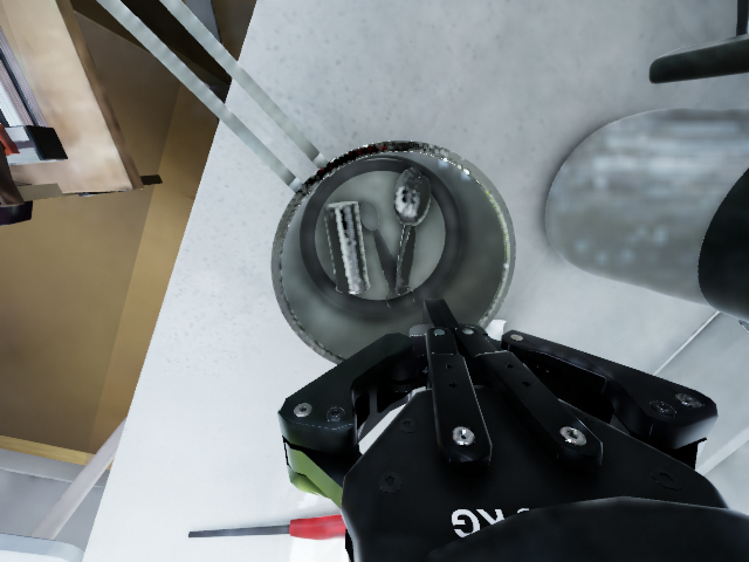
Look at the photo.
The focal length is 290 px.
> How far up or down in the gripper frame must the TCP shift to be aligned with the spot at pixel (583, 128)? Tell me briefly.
12.3 centimeters up in the wrist view.
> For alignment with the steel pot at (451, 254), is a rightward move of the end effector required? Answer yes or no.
Yes.
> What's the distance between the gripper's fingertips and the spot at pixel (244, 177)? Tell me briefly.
About 21.4 centimeters straight-line.
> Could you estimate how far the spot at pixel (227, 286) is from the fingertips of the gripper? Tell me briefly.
23.0 centimeters, roughly.
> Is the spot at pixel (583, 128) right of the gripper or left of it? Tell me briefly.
Should be right.
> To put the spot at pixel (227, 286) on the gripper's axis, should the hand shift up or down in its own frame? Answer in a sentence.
In the gripper's own frame, the vertical direction toward the spot at pixel (227, 286) is down.
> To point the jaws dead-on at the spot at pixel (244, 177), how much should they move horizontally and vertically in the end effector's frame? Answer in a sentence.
Move the gripper 15.5 centimeters left and 7.8 centimeters up.
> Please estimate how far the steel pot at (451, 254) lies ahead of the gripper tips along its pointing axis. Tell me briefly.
14.2 centimeters more.
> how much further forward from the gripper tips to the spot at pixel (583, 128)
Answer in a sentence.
It's 15.9 centimeters.
